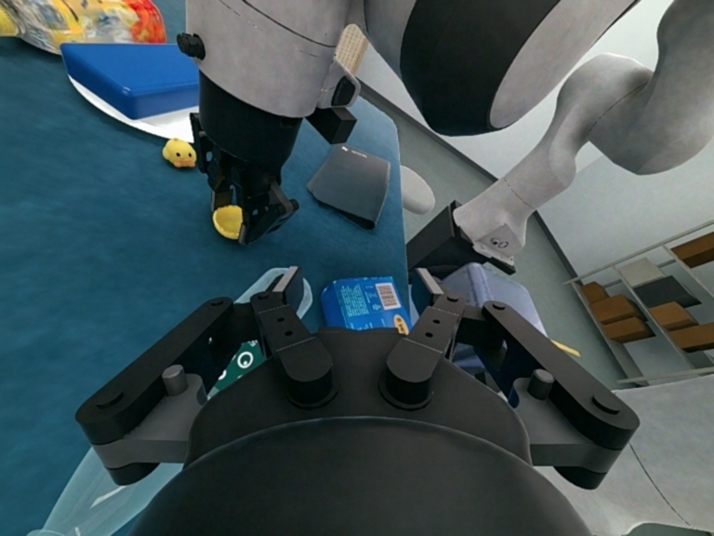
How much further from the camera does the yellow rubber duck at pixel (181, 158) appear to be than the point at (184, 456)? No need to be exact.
about 24 cm
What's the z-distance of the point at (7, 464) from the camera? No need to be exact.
about 15 cm
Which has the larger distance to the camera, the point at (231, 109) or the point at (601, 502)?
the point at (601, 502)
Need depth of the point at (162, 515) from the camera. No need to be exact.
about 3 cm
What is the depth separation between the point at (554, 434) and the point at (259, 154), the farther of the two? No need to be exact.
about 13 cm
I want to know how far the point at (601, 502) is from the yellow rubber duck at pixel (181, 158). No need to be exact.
about 60 cm
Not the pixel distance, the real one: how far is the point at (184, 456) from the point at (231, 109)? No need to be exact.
about 19 cm
